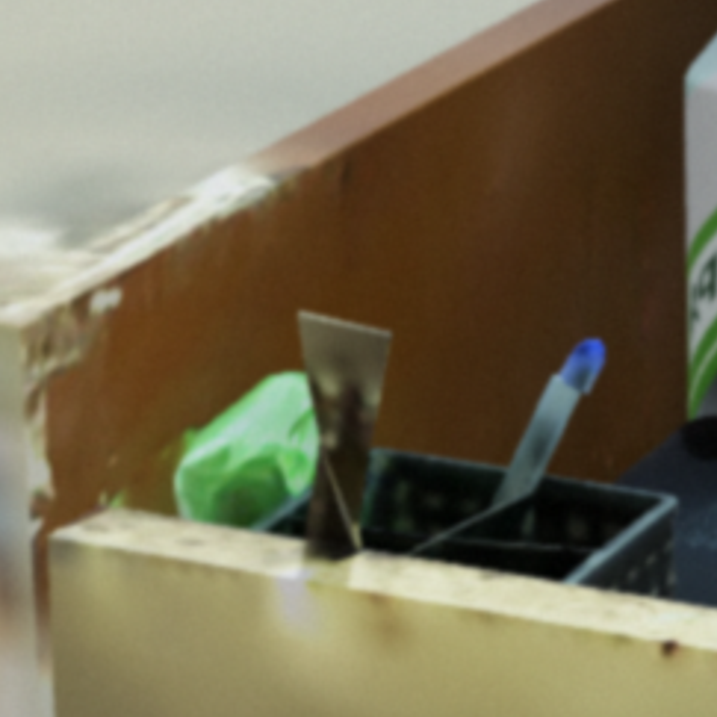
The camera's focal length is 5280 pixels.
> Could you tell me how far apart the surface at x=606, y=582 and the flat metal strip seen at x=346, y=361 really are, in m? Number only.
0.10
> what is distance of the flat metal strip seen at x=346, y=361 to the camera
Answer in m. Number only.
1.17
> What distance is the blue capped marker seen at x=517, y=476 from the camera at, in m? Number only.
1.26
